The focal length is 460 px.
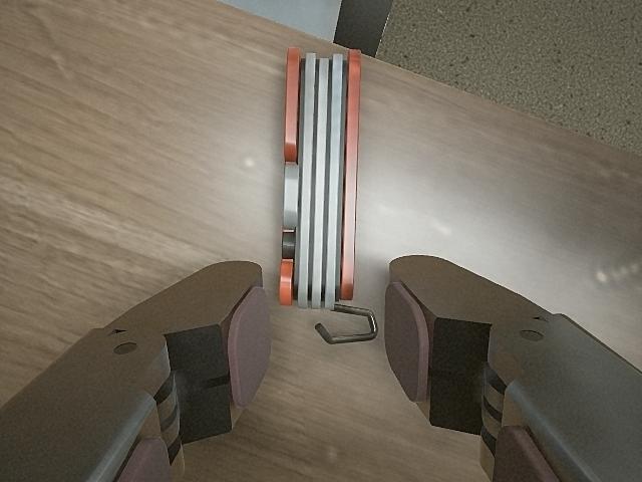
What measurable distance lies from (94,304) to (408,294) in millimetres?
147

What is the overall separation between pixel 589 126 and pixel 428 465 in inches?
46.08

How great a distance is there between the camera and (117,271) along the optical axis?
0.682 ft

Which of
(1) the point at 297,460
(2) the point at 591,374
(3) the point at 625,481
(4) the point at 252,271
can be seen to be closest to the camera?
(3) the point at 625,481

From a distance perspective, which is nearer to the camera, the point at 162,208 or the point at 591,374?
the point at 591,374

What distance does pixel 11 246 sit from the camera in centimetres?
20.8

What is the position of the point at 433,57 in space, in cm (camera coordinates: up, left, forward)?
(44.7, -27.6, 113.2)

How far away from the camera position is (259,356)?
0.14m

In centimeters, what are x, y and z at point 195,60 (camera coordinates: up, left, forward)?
(8.1, 5.7, 20.8)

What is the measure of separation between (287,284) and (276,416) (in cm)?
6.5

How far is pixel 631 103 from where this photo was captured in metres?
1.13

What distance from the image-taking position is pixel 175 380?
0.378 feet

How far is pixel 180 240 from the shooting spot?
0.21 meters

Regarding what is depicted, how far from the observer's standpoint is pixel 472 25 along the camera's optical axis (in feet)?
3.72

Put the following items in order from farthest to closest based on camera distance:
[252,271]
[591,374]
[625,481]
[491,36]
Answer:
1. [491,36]
2. [252,271]
3. [591,374]
4. [625,481]

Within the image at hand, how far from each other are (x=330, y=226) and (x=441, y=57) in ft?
3.56

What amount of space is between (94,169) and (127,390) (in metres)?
0.15

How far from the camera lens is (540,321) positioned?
110 millimetres

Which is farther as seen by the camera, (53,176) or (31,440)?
(53,176)

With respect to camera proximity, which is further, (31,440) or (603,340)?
(603,340)

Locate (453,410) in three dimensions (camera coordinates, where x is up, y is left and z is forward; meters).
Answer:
(-0.045, -0.035, 0.123)

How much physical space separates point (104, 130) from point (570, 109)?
1195 mm

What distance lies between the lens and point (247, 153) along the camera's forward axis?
0.684 feet
